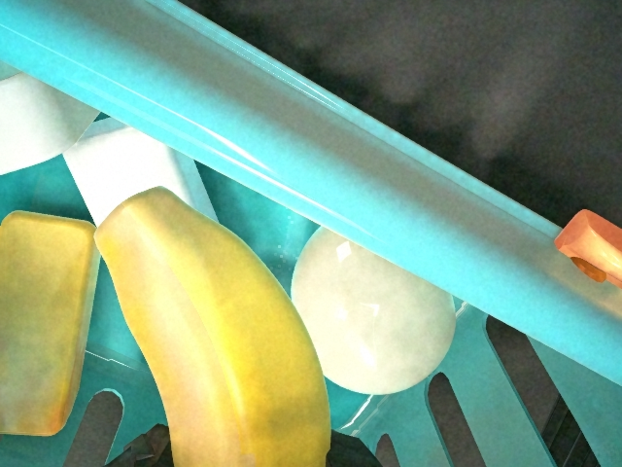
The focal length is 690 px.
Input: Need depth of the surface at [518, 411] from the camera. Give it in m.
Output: 0.201
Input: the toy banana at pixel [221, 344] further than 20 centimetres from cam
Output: nope
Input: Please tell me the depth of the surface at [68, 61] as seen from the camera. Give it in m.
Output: 0.064
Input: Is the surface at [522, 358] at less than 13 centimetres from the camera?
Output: nope
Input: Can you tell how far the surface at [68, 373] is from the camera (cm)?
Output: 20.9
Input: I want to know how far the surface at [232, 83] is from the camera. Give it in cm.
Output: 7.3
